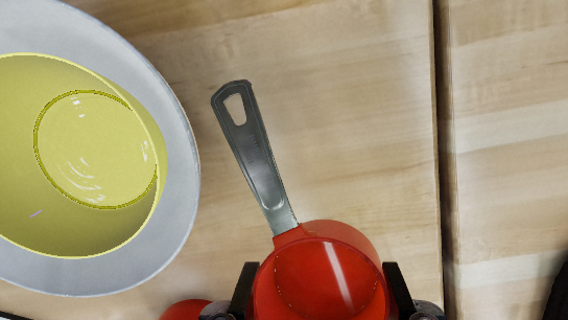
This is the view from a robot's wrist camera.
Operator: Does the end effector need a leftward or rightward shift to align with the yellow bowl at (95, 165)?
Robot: left
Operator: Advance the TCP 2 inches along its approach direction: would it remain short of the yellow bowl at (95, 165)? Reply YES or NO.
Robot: YES
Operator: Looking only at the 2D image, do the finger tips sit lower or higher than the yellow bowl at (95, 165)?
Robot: lower
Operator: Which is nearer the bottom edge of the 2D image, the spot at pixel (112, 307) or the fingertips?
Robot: the spot at pixel (112, 307)
